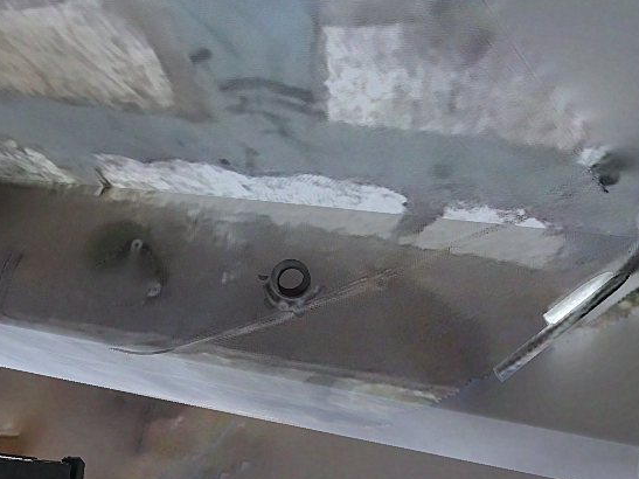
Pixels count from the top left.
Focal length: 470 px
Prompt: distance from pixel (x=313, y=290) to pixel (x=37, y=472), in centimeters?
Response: 51.7 centimeters.

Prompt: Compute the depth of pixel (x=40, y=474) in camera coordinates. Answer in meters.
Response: 0.072 meters.

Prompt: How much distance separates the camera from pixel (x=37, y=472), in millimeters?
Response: 71 millimeters.

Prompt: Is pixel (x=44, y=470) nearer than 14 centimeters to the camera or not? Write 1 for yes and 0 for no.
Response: 1

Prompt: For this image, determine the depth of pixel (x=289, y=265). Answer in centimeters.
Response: 58.8 centimeters.

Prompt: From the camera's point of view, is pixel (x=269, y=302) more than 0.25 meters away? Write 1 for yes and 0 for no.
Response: 1

